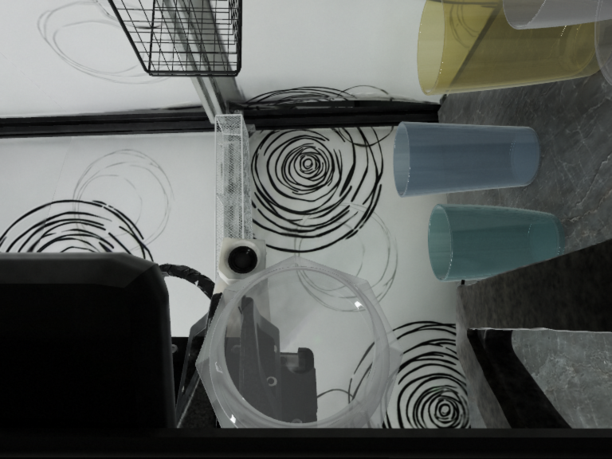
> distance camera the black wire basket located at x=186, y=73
About 41.8 centimetres from the camera.
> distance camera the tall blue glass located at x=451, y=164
About 46.2 centimetres from the camera.
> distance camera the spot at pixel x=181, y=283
About 82.3 centimetres from the camera.
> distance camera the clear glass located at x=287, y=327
About 14.6 centimetres from the camera.
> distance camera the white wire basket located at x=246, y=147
About 80.5 centimetres from the camera.
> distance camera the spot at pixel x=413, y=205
About 85.0 centimetres from the camera.
